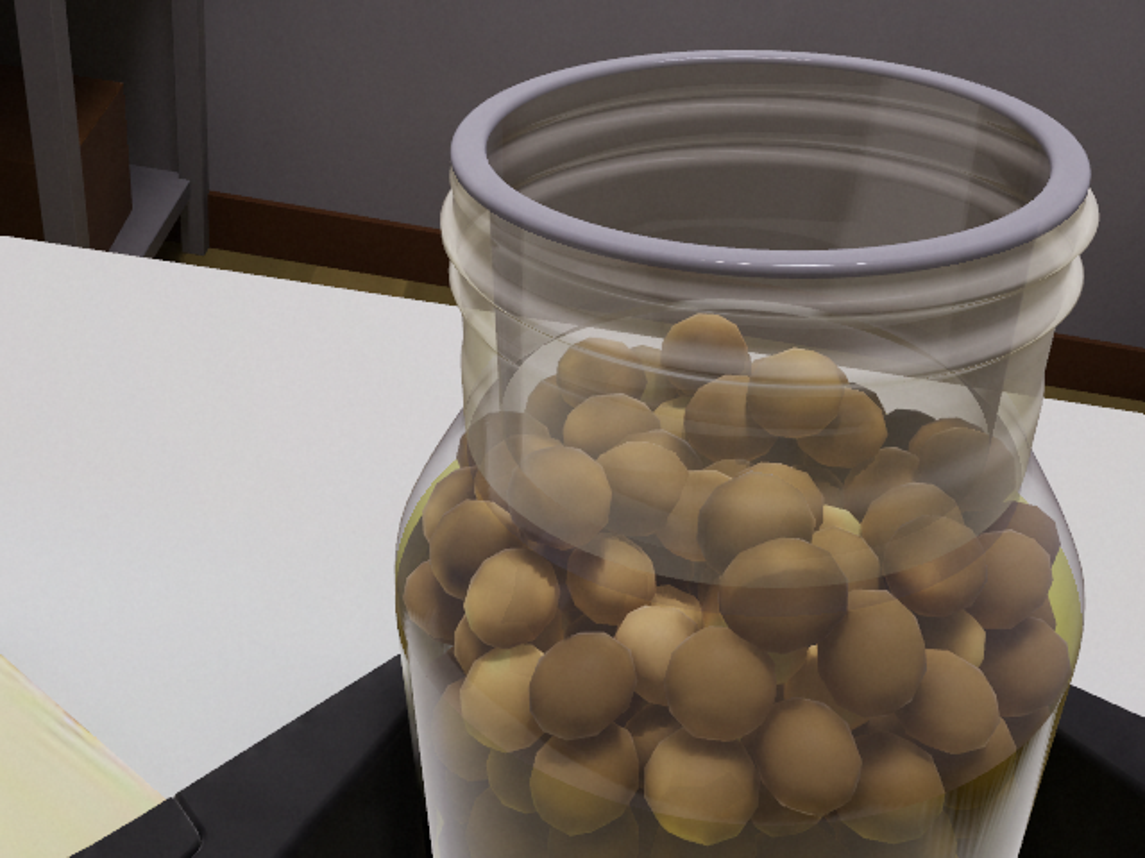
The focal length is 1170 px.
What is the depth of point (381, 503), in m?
0.205
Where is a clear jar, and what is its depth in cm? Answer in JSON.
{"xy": [829, 349], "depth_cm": 5.4}
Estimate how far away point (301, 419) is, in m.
0.219
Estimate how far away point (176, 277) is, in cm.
24.7
